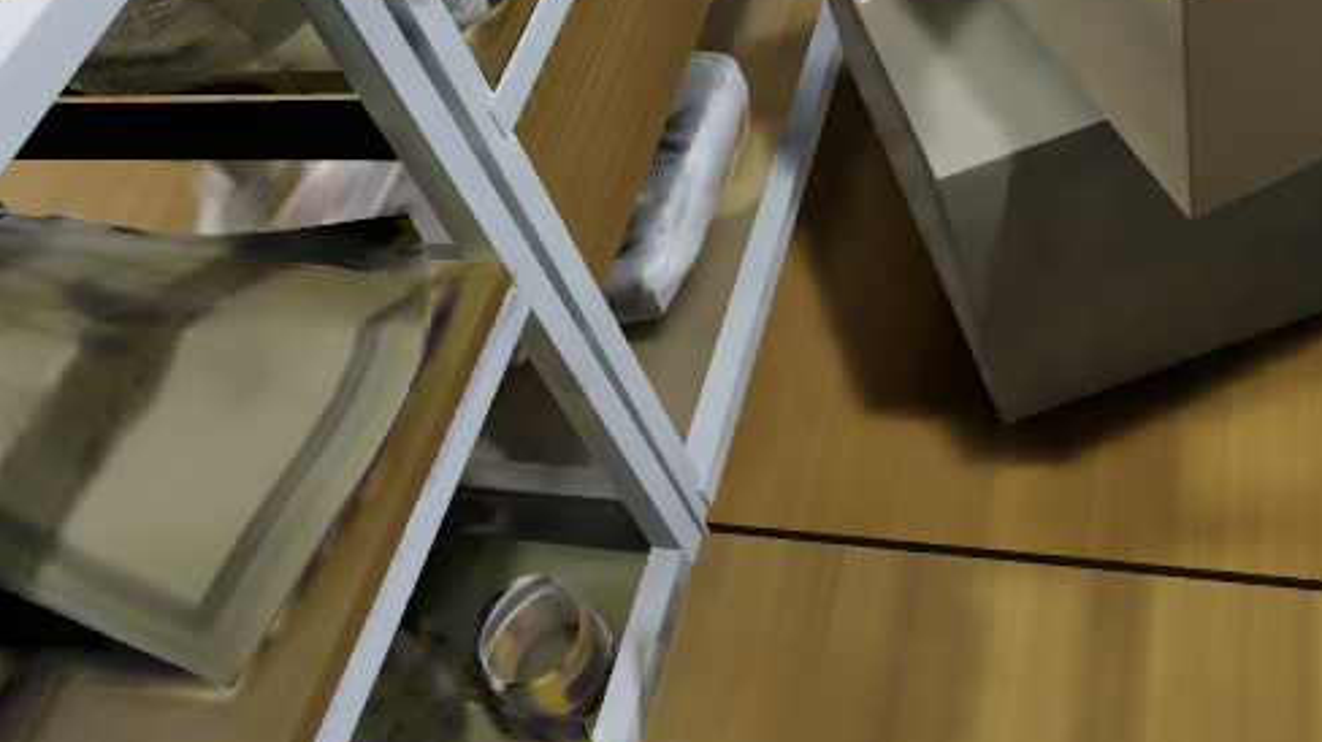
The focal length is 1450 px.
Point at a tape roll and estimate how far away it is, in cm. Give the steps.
Pixel: (600, 651)
Endpoints: (498, 698), (590, 606)
Size in the image = √((590 − 498)² + (698 − 606)²) = 130 px
True size ≈ 8.2 cm
Distance = focal length × true size / size in the image = 1450 × 8.2 / 130 = 91.5 cm
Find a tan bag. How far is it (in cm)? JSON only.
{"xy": [98, 407], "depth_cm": 65.7}
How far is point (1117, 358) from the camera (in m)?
1.028
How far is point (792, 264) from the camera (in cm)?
120.9
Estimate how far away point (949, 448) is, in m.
1.057
